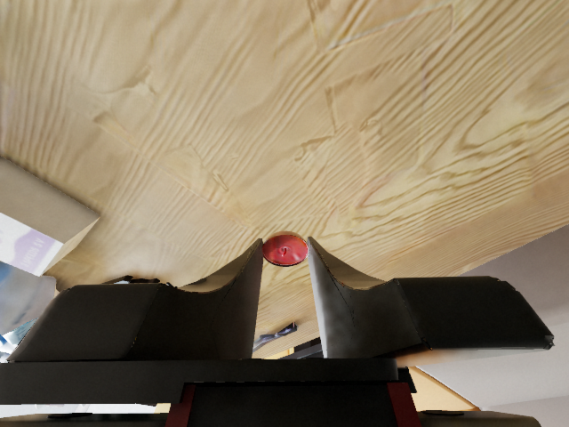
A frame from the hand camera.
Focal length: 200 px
### Which is nearest the camera out of point (x=308, y=141) and point (x=312, y=231)?
point (x=308, y=141)

### Camera distance of point (x=283, y=164) in m? No need to be exact.
~0.18m

### depth from camera for point (x=18, y=27)
Use m. No need to be exact.
~0.13m

### Between point (x=376, y=280) and point (x=420, y=56), which is nearer the lens?
point (x=376, y=280)

